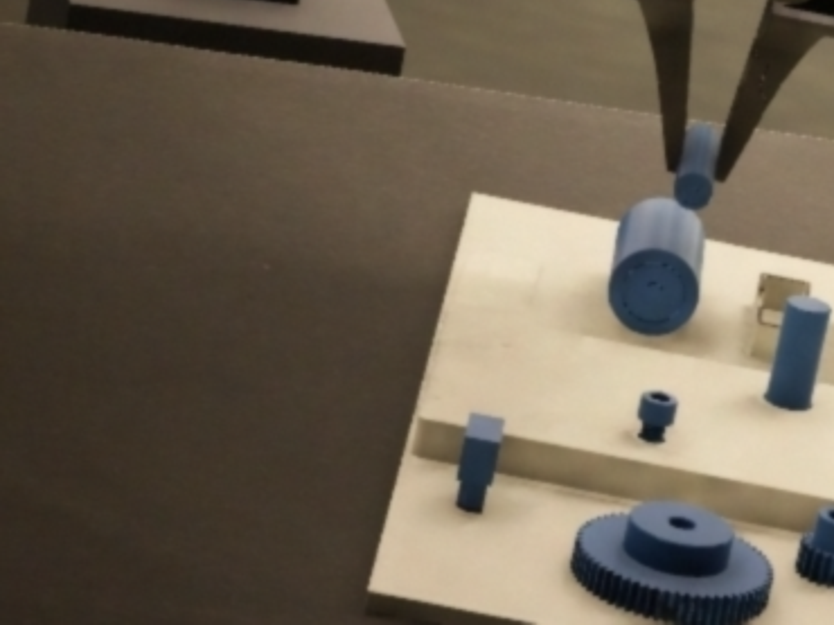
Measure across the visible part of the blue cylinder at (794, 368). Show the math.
True span ~ 3.9 cm
Edge pixels: (785, 410), (810, 298)
Span in the image = sqrt((810 - 785)**2 + (410 - 298)**2) = 115 px
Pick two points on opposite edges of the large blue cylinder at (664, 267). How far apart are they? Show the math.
True span ~ 3.2 cm
Edge pixels: (611, 262), (700, 271)
Span in the image = sqrt((700 - 611)**2 + (271 - 262)**2) = 89 px
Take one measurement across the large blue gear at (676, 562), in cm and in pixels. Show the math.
True span ~ 6.2 cm
Edge pixels: (575, 540), (771, 584)
Span in the image = sqrt((771 - 575)**2 + (584 - 540)**2) = 201 px
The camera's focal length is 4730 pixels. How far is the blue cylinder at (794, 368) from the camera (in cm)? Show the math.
Distance = focal length * true span / span in the image = 4730 * 3.9 / 115 = 160.4 cm
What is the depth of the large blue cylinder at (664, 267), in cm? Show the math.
Distance = focal length * true span / span in the image = 4730 * 3.2 / 89 = 170.1 cm
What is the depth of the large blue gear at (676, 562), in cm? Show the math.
Distance = focal length * true span / span in the image = 4730 * 6.2 / 201 = 145.9 cm
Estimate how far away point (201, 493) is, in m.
1.476
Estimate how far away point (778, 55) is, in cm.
166.1
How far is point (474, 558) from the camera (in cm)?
145.5
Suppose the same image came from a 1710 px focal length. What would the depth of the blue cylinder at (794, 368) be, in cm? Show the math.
Distance = focal length * true span / span in the image = 1710 * 3.9 / 115 = 58.0 cm
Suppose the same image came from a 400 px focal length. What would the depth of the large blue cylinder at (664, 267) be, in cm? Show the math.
Distance = focal length * true span / span in the image = 400 * 3.2 / 89 = 14.4 cm
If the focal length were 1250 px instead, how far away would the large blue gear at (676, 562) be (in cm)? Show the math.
Distance = focal length * true span / span in the image = 1250 * 6.2 / 201 = 38.6 cm
